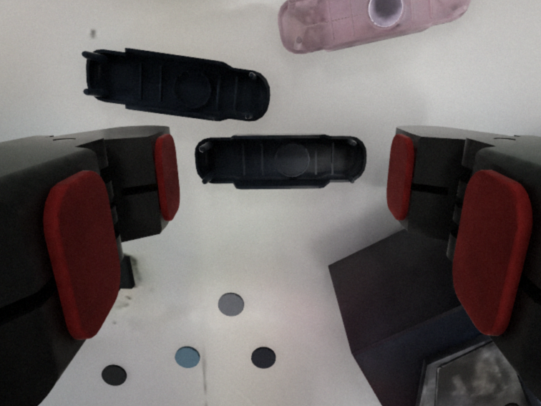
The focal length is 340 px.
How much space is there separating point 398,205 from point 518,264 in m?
0.078

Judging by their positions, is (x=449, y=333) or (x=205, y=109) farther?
(x=205, y=109)

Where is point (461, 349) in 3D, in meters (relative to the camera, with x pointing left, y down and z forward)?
(-0.070, 0.053, 0.121)

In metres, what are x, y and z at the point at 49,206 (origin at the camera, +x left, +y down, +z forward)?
(0.040, 0.001, 0.064)

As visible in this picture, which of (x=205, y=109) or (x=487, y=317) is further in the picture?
(x=205, y=109)

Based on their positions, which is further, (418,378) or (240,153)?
(240,153)

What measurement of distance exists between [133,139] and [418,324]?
122 mm

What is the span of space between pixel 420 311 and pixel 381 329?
0.016m

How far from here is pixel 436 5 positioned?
0.538ft

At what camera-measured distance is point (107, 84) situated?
0.181 meters

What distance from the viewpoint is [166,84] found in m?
0.180

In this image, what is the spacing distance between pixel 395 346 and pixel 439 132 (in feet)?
0.277

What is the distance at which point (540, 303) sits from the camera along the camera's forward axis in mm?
58

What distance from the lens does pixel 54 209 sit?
0.064m

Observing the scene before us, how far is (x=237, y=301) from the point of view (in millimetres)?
213

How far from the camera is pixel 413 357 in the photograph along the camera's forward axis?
126mm

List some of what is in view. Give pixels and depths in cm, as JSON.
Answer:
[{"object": "black housing", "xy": [177, 94], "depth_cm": 17.9}]

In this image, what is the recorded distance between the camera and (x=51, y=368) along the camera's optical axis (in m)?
0.065
